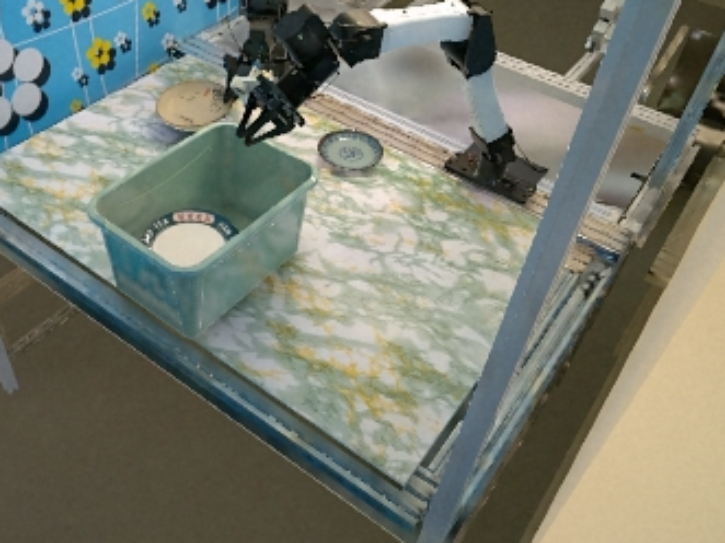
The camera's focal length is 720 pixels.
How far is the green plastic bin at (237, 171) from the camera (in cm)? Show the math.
Real size ~ 38.9 cm
Edge pixels: (119, 288), (284, 149)
Size in pixels = sqrt((284 - 119)**2 + (288 - 149)**2) = 216 px
Distance from the camera = focal length * real size / size in pixels = 720 * 38.9 / 216 = 129.7 cm
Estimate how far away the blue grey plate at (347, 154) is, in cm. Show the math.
Real size ~ 14.9 cm
Edge pixels: (318, 149), (383, 149)
Size in pixels = 383 - 318 = 65 px
Distance from the camera = focal length * real size / size in pixels = 720 * 14.9 / 65 = 165.0 cm
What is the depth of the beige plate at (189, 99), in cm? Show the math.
Real size ~ 17.4 cm
Edge pixels: (156, 106), (231, 106)
Size in pixels = 231 - 156 = 75 px
Distance from the camera = focal length * real size / size in pixels = 720 * 17.4 / 75 = 167.0 cm
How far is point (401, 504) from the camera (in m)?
1.07
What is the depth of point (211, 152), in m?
1.39
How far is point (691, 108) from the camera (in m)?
1.49
